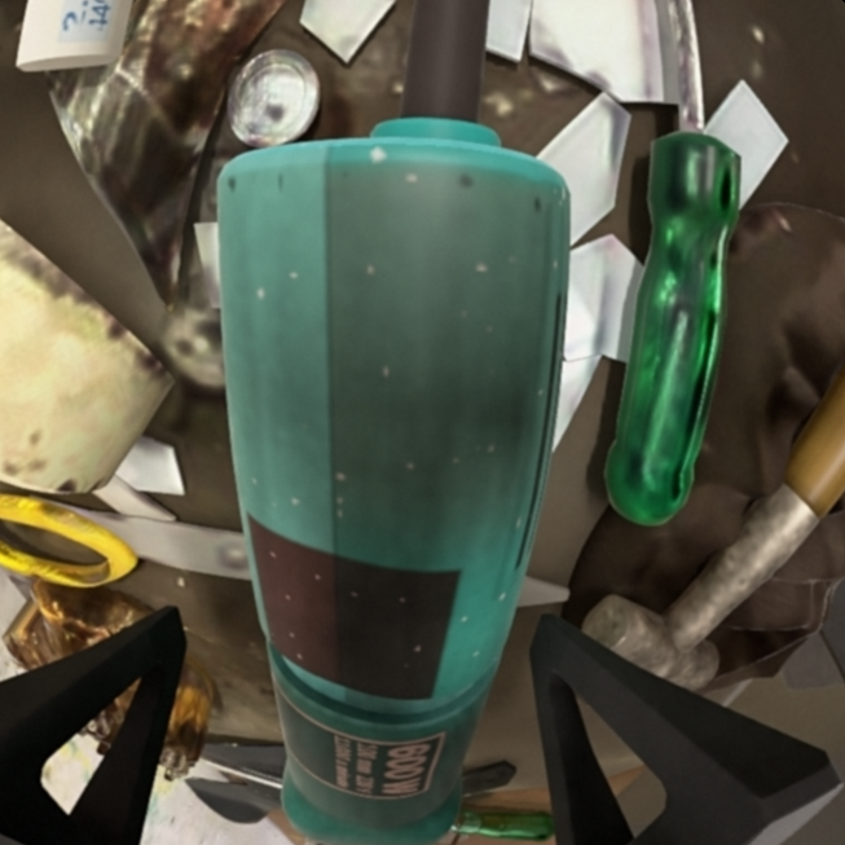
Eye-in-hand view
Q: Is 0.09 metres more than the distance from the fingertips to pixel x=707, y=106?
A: no
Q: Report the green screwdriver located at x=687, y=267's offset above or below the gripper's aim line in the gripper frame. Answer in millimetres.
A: Move 90 millimetres up.
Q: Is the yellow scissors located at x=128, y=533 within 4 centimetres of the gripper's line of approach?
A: no
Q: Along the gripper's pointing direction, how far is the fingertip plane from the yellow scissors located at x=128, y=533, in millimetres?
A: 55 millimetres or so.
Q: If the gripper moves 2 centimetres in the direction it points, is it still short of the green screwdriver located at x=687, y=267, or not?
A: no
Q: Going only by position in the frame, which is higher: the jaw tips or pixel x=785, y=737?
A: The jaw tips are higher in the frame.
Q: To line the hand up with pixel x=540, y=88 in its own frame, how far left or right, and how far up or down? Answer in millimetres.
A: It's 42 millimetres right and 131 millimetres up.
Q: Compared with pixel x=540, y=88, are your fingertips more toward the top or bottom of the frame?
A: The fingertips are closer to the bottom edge than pixel x=540, y=88.
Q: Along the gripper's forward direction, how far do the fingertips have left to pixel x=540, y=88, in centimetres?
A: That'd be 2.7 centimetres.
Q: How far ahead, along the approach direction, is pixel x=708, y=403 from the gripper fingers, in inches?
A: Close to 0.4 inches.
